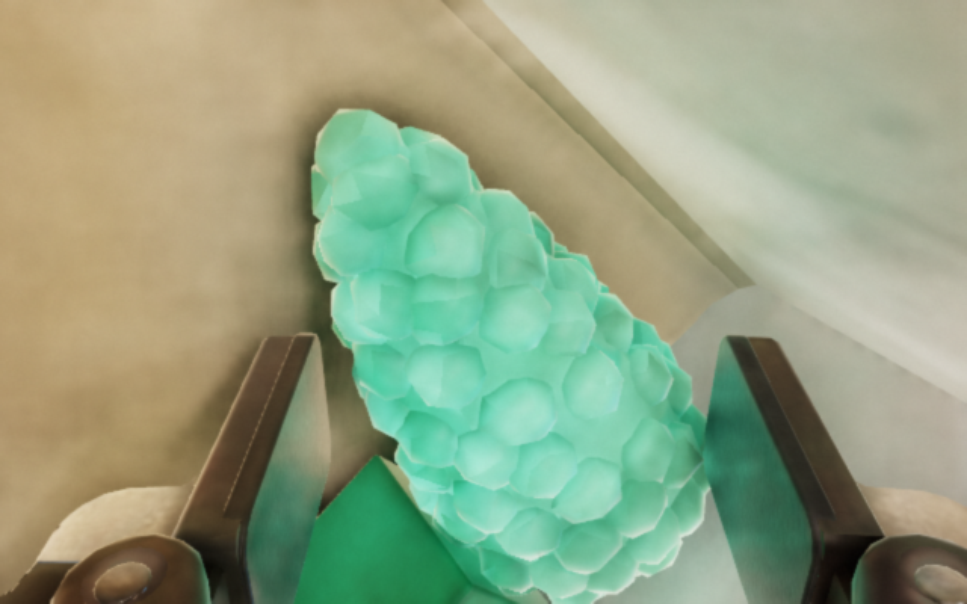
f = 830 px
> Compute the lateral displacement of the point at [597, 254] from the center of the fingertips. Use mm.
right: 14
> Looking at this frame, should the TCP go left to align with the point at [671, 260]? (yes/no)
no
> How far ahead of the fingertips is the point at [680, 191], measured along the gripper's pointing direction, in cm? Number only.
1.5
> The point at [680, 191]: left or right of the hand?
right
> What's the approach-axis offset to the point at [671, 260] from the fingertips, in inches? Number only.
1.3
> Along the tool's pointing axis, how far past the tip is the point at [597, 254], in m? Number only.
0.026
